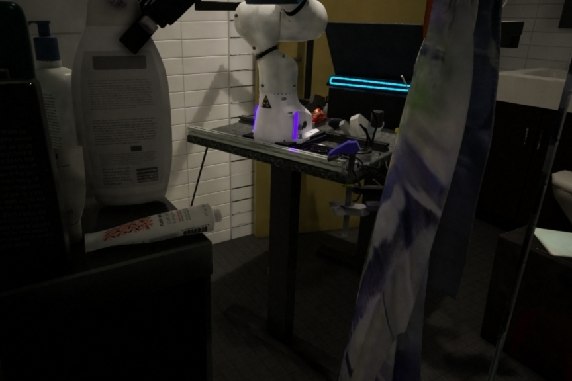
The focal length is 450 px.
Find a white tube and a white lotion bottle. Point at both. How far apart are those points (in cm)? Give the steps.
White tube: at (176, 221), depth: about 43.9 cm
White lotion bottle: at (114, 151), depth: about 49.4 cm
Difference across the image: about 10.6 cm
Depth difference = 49.4 - 43.9 = 5.5 cm
Total distance = sqrt(difference across the image^2 + depth difference^2) = sqrt(10.6^2 + 5.5^2) = 11.9 cm
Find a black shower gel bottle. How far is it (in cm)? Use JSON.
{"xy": [5, 134], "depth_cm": 34.6}
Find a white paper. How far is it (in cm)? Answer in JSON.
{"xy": [549, 239], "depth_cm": 148.5}
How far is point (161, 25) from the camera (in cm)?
45.7
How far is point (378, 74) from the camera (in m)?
1.582
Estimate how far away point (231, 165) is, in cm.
226.3
